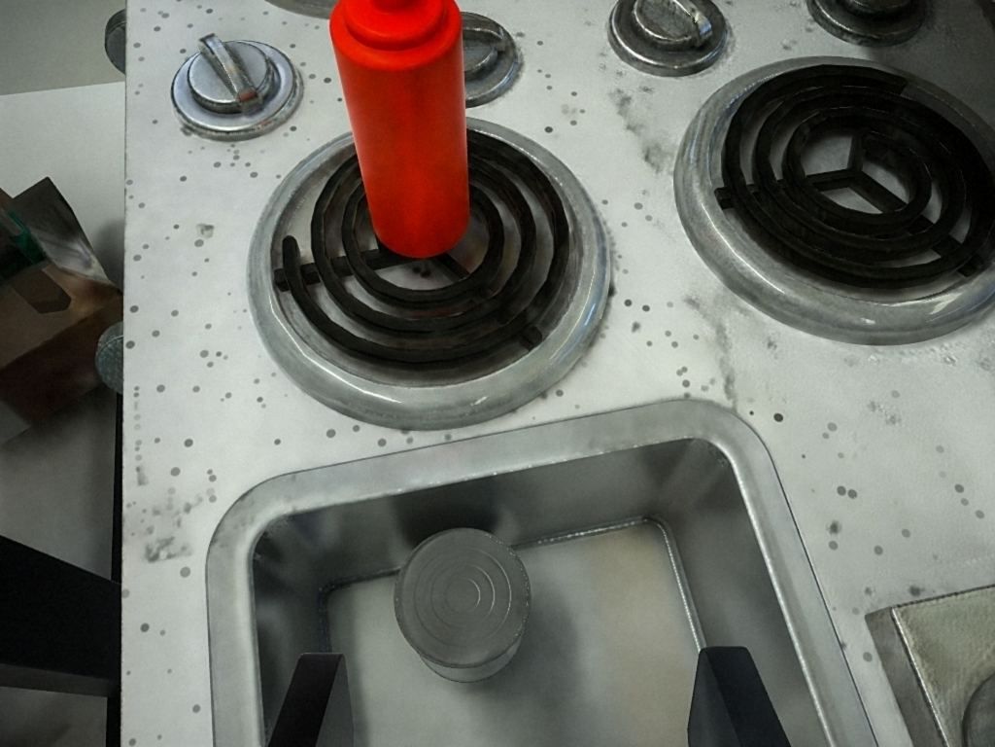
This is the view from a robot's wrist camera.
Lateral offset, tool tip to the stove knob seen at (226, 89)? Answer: 11.4 cm left
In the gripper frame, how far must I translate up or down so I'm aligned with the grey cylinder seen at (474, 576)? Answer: 5.7 cm down
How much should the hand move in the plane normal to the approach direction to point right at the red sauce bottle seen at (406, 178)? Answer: 3.1 cm left, 6.3 cm up
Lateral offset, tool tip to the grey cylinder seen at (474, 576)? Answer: 1.1 cm left
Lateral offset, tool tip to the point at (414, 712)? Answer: 3.5 cm left
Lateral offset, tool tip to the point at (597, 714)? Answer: 3.3 cm right
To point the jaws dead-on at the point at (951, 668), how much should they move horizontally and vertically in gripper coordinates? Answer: 12.3 cm right, 5.9 cm down
